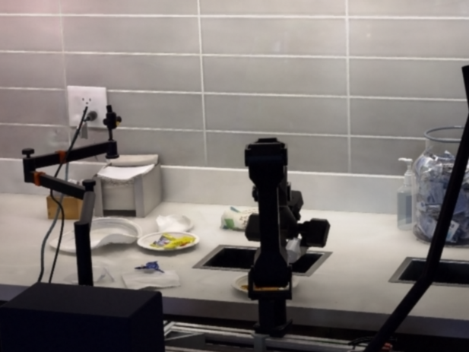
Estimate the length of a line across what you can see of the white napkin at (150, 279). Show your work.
Physical size: about 12.4 cm
Edges: (123, 281), (178, 278)
Size in pixels = sqrt((178 - 123)^2 + (281 - 278)^2) = 55 px
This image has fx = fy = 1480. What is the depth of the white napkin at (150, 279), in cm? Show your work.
Depth = focal length * physical size / size in pixels = 1480 * 12.4 / 55 = 333.7 cm
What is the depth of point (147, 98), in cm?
398.6
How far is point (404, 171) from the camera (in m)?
3.803
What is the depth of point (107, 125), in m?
3.334
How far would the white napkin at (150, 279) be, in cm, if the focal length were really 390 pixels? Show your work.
Depth = focal length * physical size / size in pixels = 390 * 12.4 / 55 = 87.9 cm
